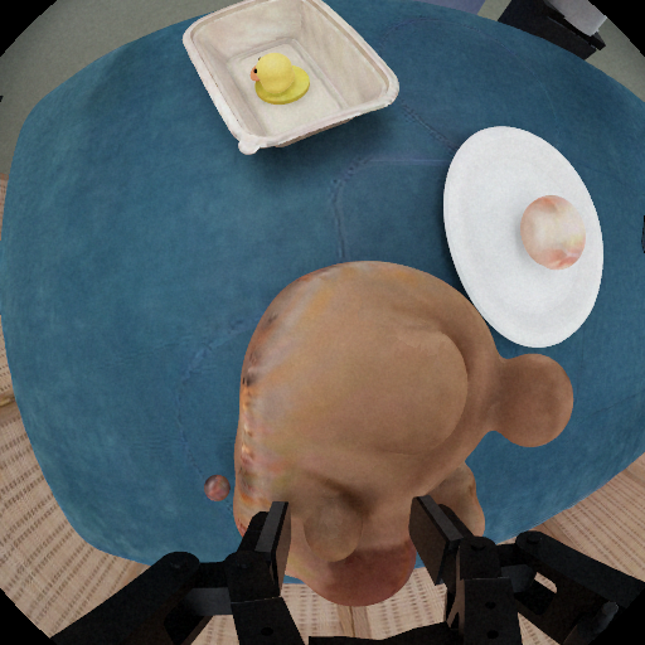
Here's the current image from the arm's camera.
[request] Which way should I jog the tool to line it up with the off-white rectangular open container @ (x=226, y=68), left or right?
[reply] Left
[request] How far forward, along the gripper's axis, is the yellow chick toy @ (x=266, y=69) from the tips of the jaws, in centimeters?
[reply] Around 3.5 centimeters
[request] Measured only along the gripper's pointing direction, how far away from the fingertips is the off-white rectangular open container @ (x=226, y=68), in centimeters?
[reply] Around 6.1 centimeters
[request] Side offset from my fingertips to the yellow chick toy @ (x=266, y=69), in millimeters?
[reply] 56 millimeters to the left
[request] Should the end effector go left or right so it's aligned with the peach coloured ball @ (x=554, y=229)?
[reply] Right
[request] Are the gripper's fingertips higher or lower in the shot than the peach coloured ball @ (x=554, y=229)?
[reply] Lower
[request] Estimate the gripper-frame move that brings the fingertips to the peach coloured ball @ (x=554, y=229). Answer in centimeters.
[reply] 16.3 centimeters to the right, 15.8 centimeters up and 4.7 centimeters forward
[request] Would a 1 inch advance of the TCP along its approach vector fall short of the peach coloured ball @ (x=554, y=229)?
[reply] Yes
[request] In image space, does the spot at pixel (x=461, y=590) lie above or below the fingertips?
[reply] Below
